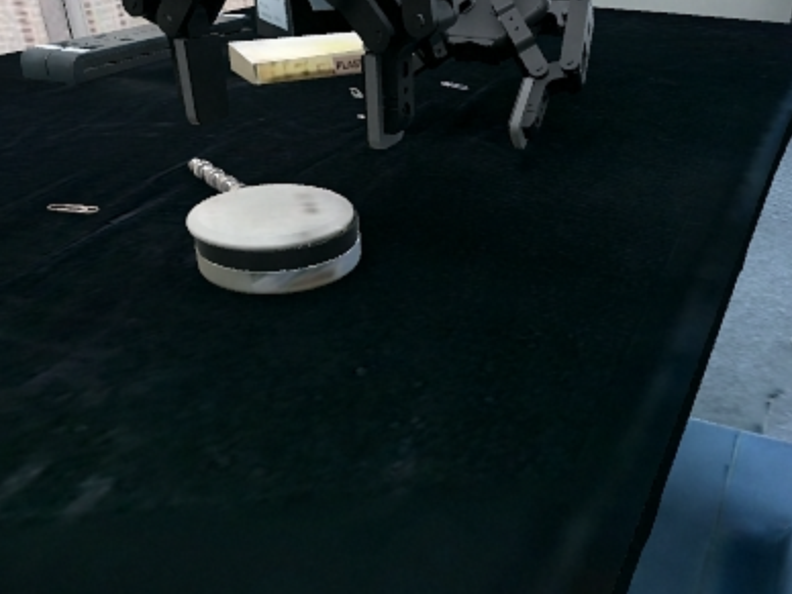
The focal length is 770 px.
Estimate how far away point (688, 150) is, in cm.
50.7
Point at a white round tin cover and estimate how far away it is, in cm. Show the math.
Location: (276, 207)
Opposite edges: (187, 217), (353, 217)
Size in pixels = 353 - 187 = 166 px
Actual size ≈ 7.2 cm
Depth = focal length · actual size / size in pixels = 770 · 7.2 / 166 = 33.4 cm
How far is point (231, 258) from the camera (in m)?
0.318
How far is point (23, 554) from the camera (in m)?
0.199
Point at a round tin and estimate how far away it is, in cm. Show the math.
Location: (262, 272)
Opposite edges: (202, 273), (359, 241)
Size in pixels = √((359 - 202)² + (273 - 241)²) = 160 px
Actual size ≈ 6.9 cm
Depth = focal length · actual size / size in pixels = 770 · 6.9 / 160 = 33.2 cm
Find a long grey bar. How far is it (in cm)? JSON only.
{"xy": [39, 58], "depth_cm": 65.6}
